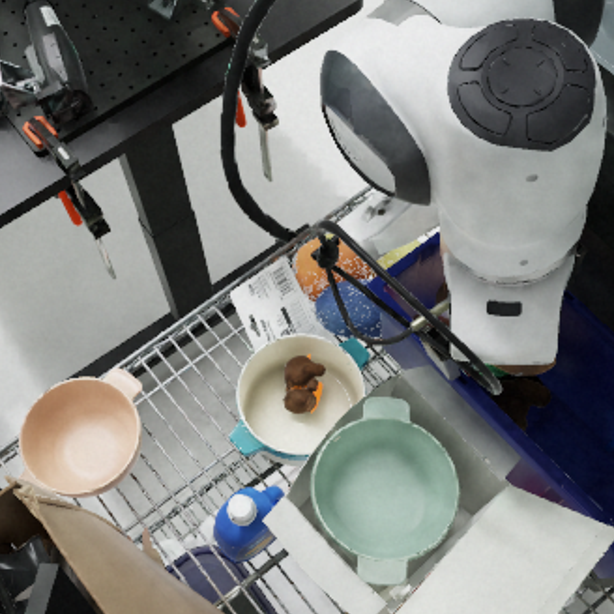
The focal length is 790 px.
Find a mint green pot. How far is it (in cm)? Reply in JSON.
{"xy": [403, 508], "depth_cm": 67.1}
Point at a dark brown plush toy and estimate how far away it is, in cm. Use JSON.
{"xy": [302, 392], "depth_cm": 78.9}
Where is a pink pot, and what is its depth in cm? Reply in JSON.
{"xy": [85, 427], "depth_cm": 82.5}
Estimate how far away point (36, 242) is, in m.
1.802
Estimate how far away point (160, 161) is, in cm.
113.1
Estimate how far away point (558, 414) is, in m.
0.783
